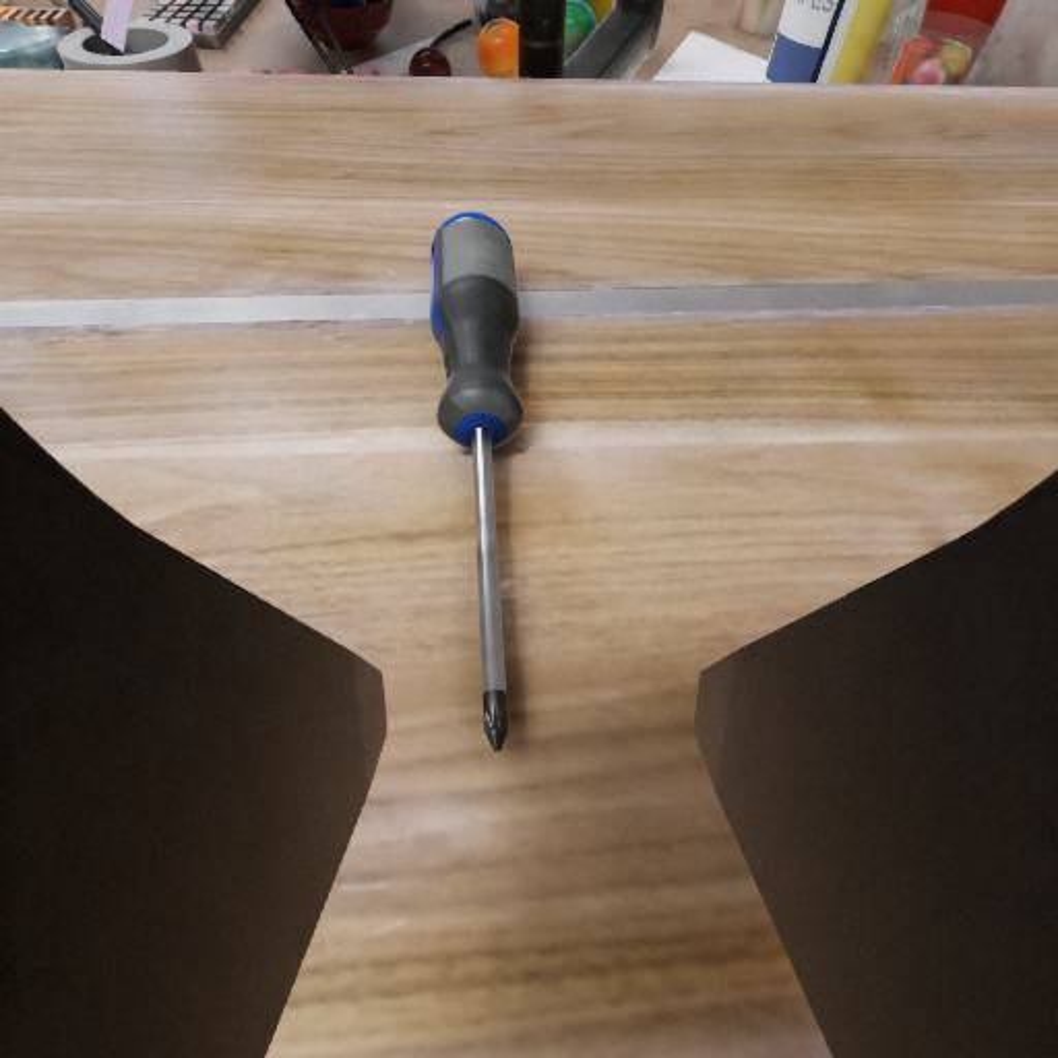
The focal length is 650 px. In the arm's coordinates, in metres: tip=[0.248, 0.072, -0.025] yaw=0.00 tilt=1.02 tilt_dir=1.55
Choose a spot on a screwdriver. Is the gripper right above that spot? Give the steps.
Screwdriver: at (488, 304)
Going straight down, the gripper lands at: (526, 804)
Gap right in the picture ≈ -0.014 m
Gap up in the picture ≈ 0.159 m
Picture right, in the arm's axes = (cos(yaw), sin(yaw)) = (cos(0.00), sin(0.00)) = (1.000, 0.000)
Picture up, in the arm's axes = (-sin(yaw), cos(yaw)) = (0.000, 1.000)
Move = gap right × picture right + gap up × picture up = -0.014 × (1.000, 0.000) + 0.159 × (0.000, 1.000) = (-0.014, 0.159) m
New position = tip + move = (0.248, 0.072) + (-0.014, 0.159) = (0.234, 0.231) m
Length of the move = √((-0.014)² + 0.159²) = 0.160 m
Lined up (within 0.02 m)? 0.160 ≥ 0.02, so no
